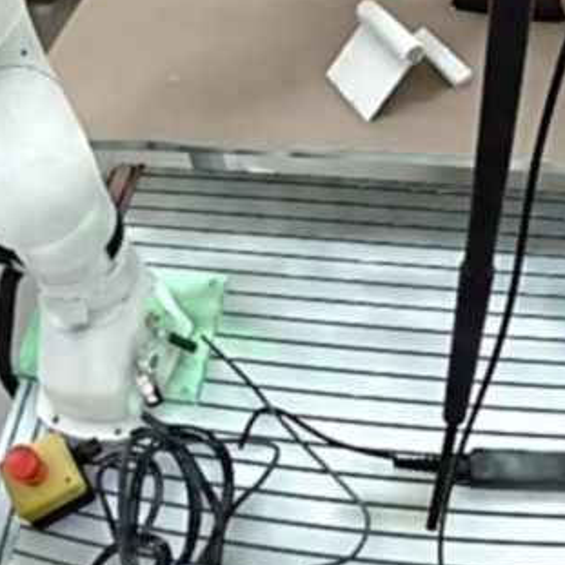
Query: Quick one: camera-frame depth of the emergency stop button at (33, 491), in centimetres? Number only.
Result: 68.3
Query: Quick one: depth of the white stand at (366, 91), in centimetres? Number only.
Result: 79.3
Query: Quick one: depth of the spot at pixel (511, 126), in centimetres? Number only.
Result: 32.0
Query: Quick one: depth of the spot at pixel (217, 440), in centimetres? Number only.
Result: 72.7
